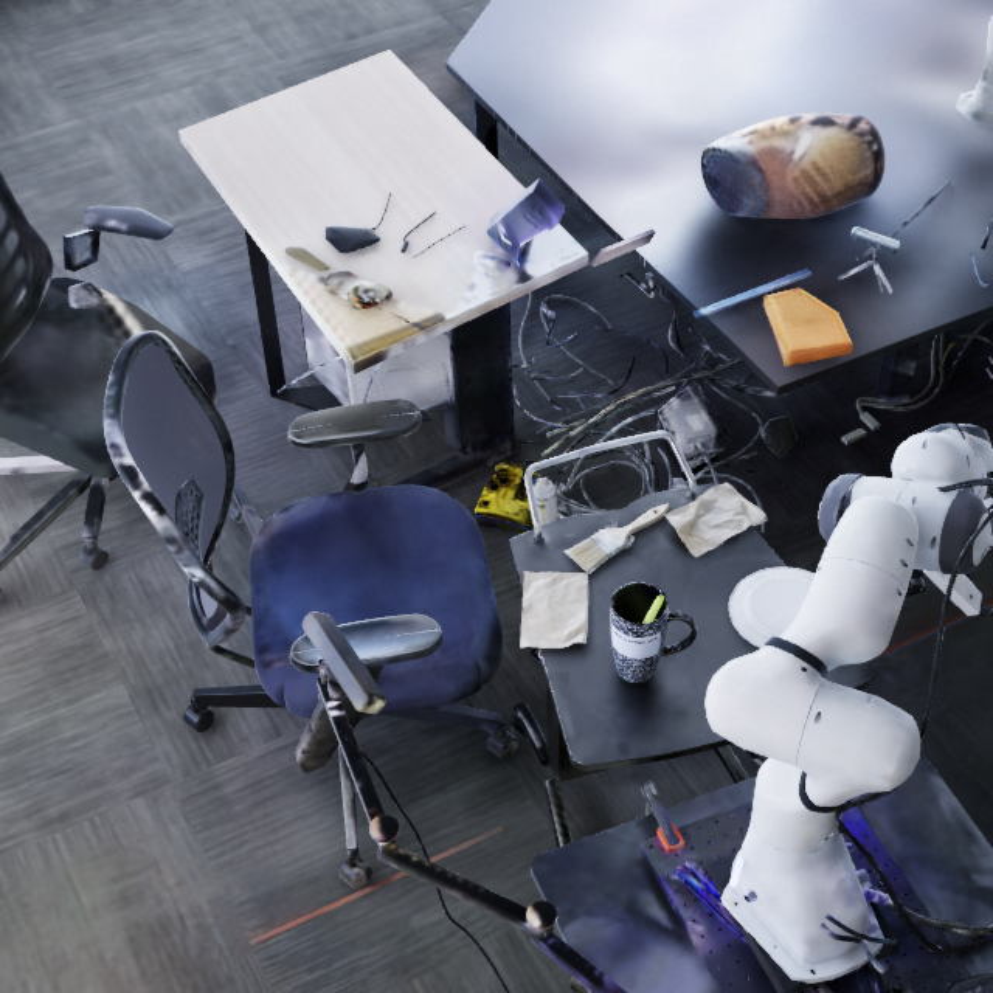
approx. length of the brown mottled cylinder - 0.40 m
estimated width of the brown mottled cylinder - 0.22 m
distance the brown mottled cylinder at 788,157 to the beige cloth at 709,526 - 1.13 m
